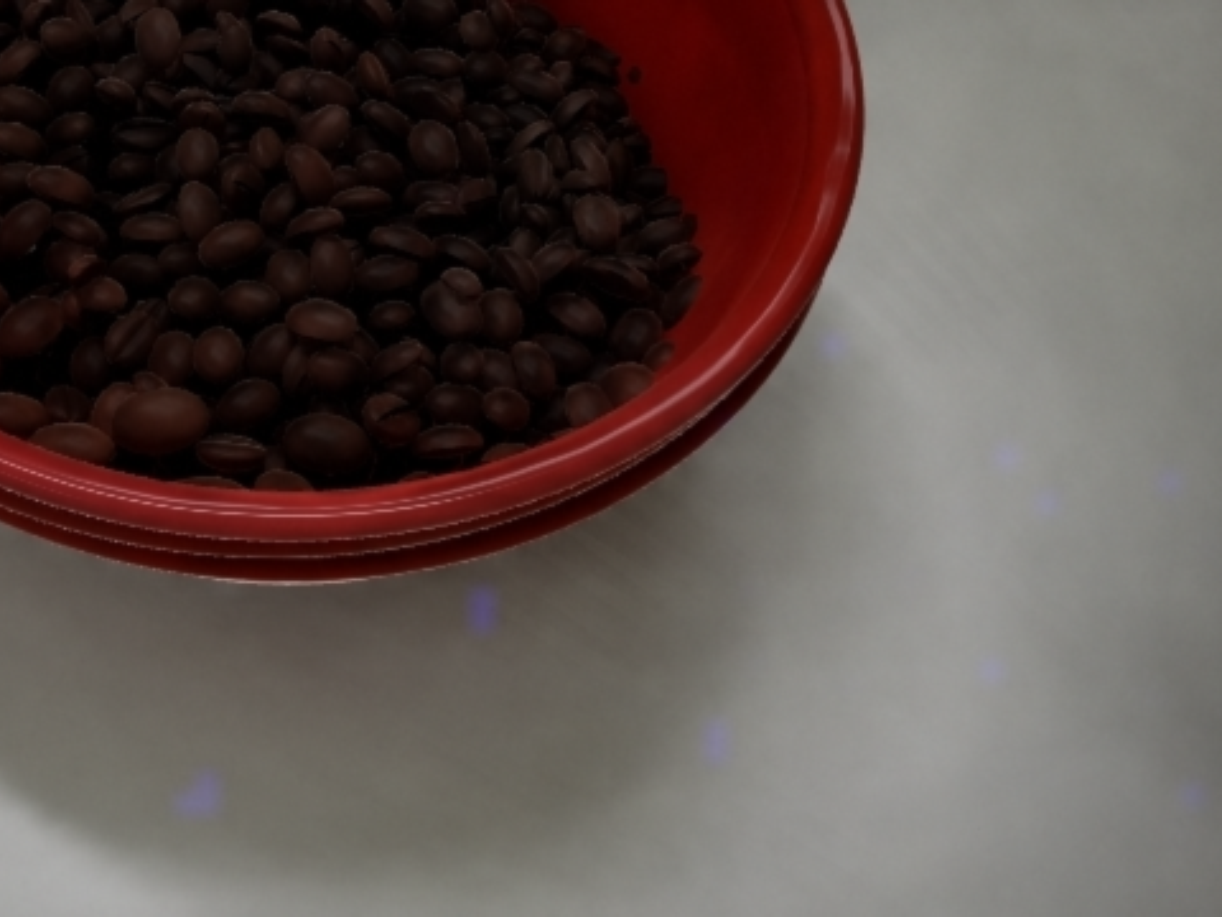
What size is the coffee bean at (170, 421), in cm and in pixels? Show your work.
Real size ≈ 1.3 cm
Opposite edges: (112, 421), (208, 421)
Size in the image = 208 - 112 = 96 px
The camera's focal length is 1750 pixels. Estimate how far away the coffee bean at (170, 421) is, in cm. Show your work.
Distance = focal length * real size / size in the image = 1750 * 1.3 / 96 = 23.7 cm
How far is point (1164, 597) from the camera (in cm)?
28.9
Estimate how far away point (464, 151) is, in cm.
27.3
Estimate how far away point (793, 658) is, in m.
0.28
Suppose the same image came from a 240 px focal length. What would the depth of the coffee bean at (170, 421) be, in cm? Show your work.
Distance = focal length * real size / size in the image = 240 * 1.3 / 96 = 3.2 cm
